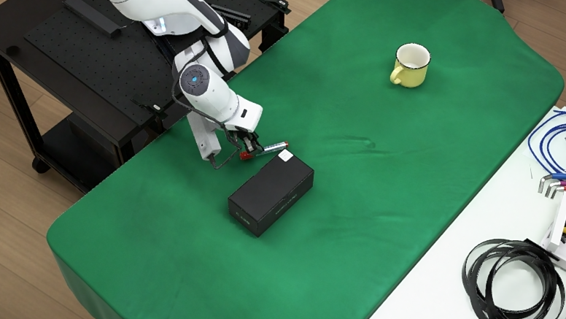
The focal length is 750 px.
1. Camera distance of point [360, 225]?
about 1.82 m
2. Seen from the camera, which is farther off, point [111, 91] or point [26, 303]?
point [26, 303]
3. How far is the yellow mug located at [412, 60] from the blue cable coil located at [548, 152]?
about 0.44 m
